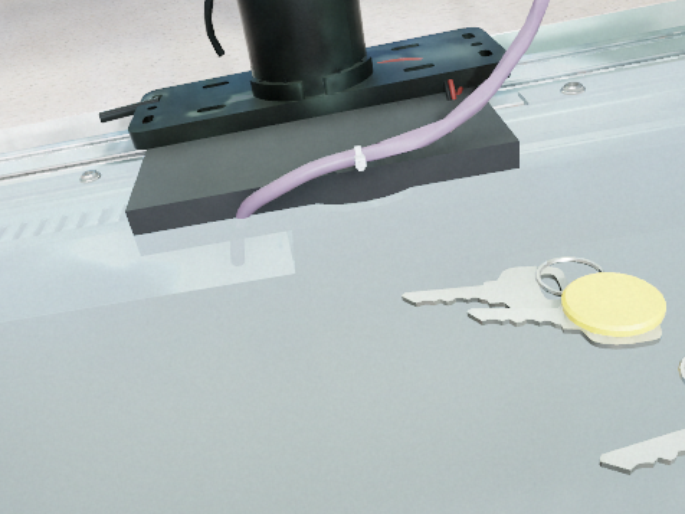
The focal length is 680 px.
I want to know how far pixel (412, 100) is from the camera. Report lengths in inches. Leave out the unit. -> 13.9
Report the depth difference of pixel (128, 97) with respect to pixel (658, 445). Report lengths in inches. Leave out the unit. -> 12.0
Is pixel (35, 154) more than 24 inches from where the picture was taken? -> Nope
